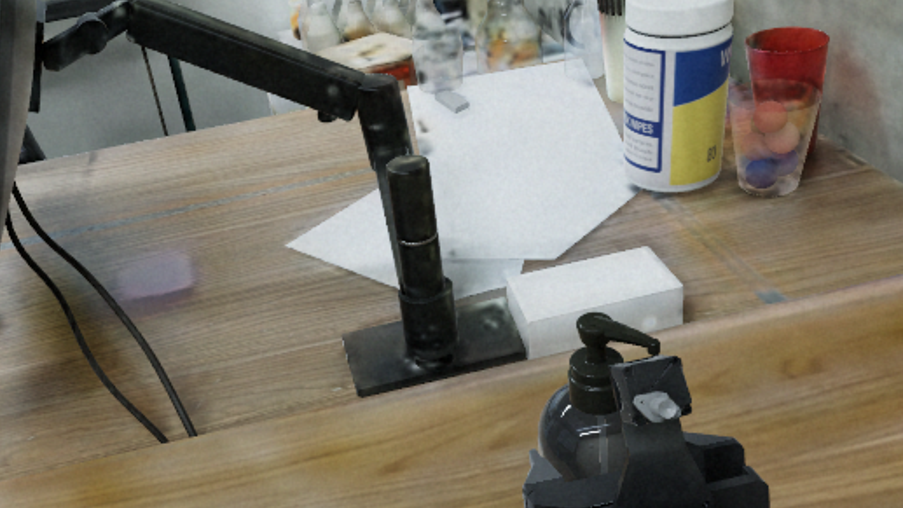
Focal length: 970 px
Measured end to end, the clear cup at [772, 161] is approximately thirteen centimetres.
